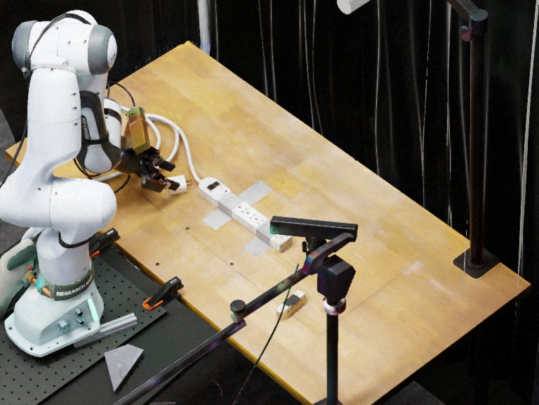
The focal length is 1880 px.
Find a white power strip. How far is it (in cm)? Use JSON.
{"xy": [244, 213], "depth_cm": 441.6}
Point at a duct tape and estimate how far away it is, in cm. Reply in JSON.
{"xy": [217, 221], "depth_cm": 443.8}
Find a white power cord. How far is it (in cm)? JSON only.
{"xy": [154, 117], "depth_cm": 466.7}
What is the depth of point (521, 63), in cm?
394.7
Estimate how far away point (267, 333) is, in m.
4.188
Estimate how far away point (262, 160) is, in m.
4.580
